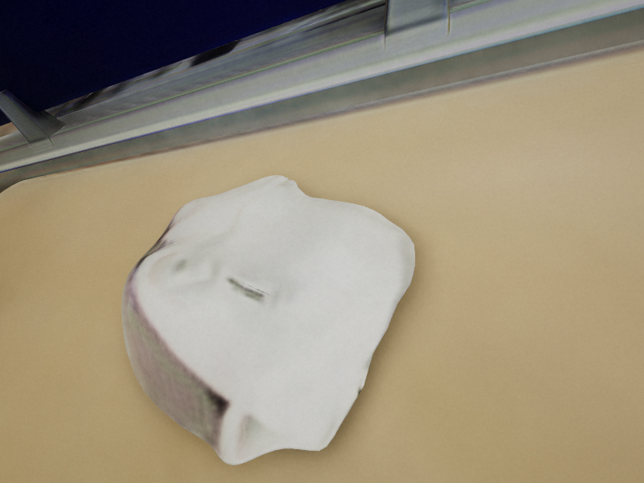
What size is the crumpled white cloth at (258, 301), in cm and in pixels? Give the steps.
True span ≈ 15.8 cm
Endpoints: (197, 436), (307, 195)
Apparent span = √((307 - 197)² + (436 - 195)²) = 265 px
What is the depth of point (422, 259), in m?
0.16
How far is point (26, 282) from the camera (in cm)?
28.6
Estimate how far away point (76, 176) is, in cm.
44.6
